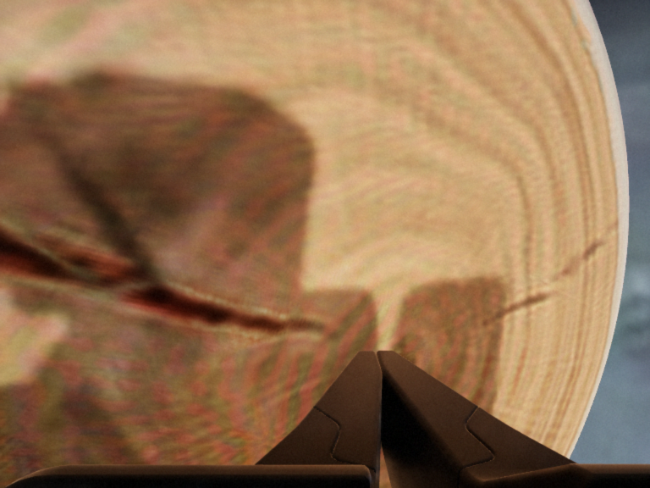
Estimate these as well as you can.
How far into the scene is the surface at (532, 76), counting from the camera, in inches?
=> 5.4 in
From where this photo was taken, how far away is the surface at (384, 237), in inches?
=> 5.0 in
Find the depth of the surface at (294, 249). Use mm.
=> 115 mm
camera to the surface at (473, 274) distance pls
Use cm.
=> 14.6 cm
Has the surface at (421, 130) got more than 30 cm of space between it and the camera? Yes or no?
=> No
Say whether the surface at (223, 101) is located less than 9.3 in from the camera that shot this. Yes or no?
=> Yes
